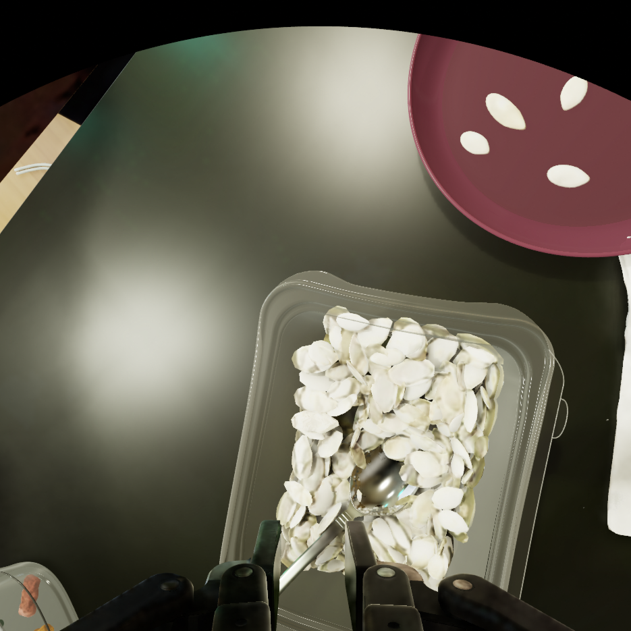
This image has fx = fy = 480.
<question>Depth estimate for the clear plastic box at pixel 529,443, please. I need it in centimetres. Reply in plain English.</question>
<answer>Depth: 21.1 cm.</answer>
<question>I need the actual distance from the pumpkin seed at pixel 567,94 to the clear plastic box at pixel 529,443, not the on-screen one. I need it in centimetres. Reply in plain English.</question>
<answer>Somewhere around 18.5 cm.</answer>
<question>Looking at this photo, what's the depth of the pumpkin seed at pixel 567,94? I need it in centimetres. Reply in plain English.</question>
<answer>About 25.9 cm from the camera.</answer>
<question>For this image, is the camera closer to point 161,551 or not, when compared with point 375,499? Reply YES or NO.</question>
<answer>NO</answer>
<question>Which one is closer up, point 375,333 or point 174,368? Reply in plain English.</question>
<answer>Point 375,333, it seems.</answer>
<question>Between point 171,486 and point 588,369, how far is it? I need it in centimetres. Reply in plain English.</question>
<answer>Roughly 26.9 cm in a straight line.</answer>
